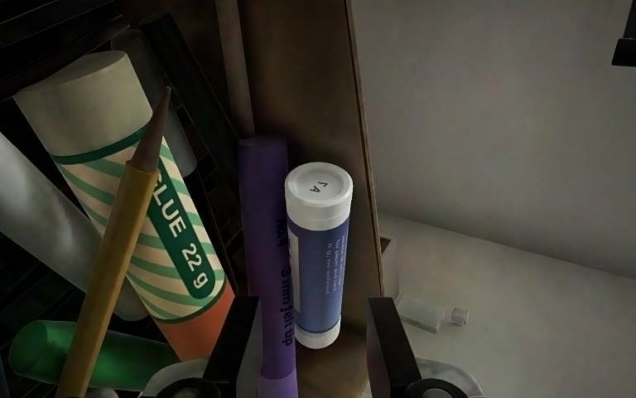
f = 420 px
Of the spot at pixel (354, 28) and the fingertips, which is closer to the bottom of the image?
the fingertips
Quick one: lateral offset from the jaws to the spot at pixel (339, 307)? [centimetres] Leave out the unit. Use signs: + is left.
-1.0
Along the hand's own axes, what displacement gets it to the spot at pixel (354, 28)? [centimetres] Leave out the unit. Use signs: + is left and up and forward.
(-1.1, +8.2, +1.2)
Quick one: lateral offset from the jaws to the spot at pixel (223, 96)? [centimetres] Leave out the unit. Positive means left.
+3.5
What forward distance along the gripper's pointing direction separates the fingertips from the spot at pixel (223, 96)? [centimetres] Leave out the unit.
5.9
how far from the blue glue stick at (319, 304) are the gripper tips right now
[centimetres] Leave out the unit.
4.8
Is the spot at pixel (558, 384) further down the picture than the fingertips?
yes
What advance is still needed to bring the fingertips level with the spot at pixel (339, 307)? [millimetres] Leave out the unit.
56
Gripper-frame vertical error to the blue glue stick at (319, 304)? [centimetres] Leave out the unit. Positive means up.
-1.7
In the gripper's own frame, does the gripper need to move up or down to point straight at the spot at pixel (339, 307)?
down
